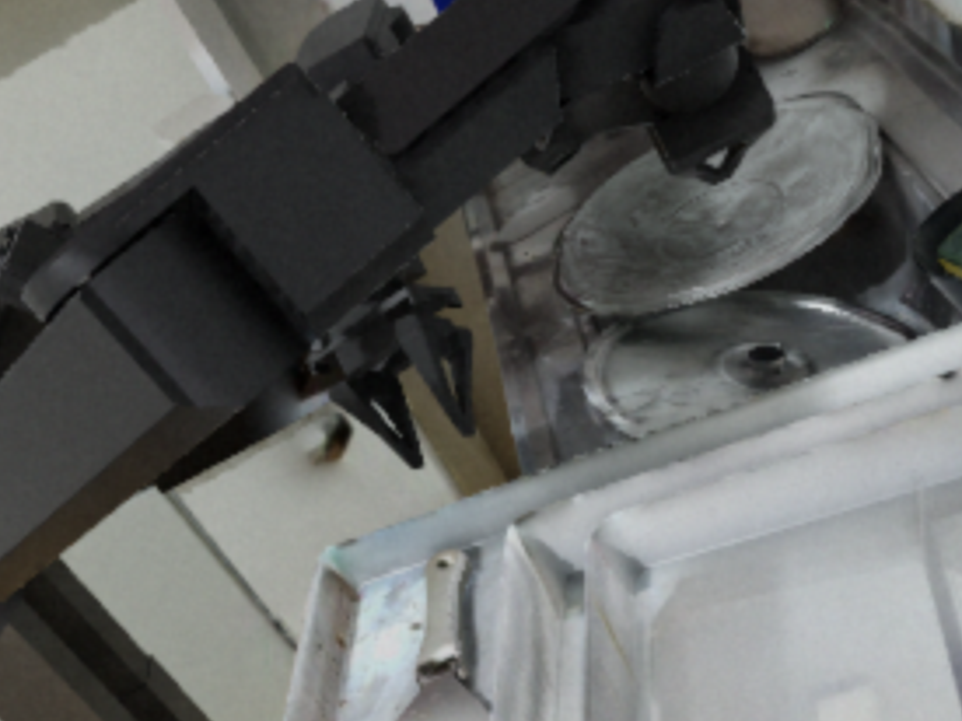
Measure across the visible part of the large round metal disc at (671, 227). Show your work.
Real size ~ 31.9 cm
Edge pixels: (553, 273), (880, 148)
Apparent size = sqrt((880 - 553)**2 + (273 - 148)**2) = 350 px
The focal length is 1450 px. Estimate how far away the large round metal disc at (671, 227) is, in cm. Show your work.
Depth = focal length * real size / apparent size = 1450 * 31.9 / 350 = 132.2 cm
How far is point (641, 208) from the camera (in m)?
1.435
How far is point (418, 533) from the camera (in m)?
1.047
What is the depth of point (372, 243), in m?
0.681
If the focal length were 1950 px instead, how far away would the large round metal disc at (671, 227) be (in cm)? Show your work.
Depth = focal length * real size / apparent size = 1950 * 31.9 / 350 = 177.7 cm
